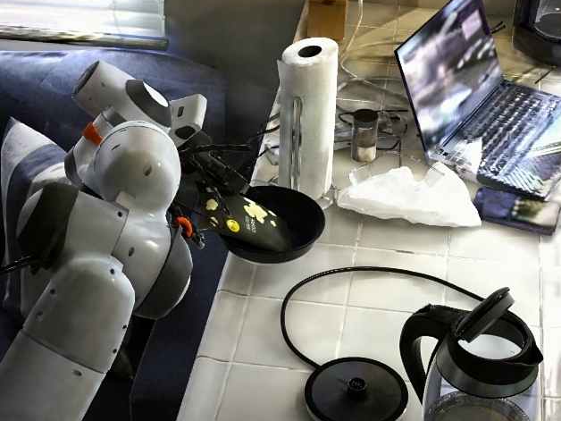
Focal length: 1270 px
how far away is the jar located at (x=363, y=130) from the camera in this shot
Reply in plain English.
From the viewpoint of this photo, the jar located at (x=363, y=130) is 7.5 feet away.
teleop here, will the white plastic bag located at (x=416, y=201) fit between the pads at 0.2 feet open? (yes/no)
no
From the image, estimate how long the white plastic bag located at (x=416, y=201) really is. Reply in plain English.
The estimated length of the white plastic bag located at (x=416, y=201) is 0.7 feet.
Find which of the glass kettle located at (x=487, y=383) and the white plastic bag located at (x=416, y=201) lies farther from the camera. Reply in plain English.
Of the glass kettle located at (x=487, y=383) and the white plastic bag located at (x=416, y=201), the more distant from the viewpoint is the white plastic bag.
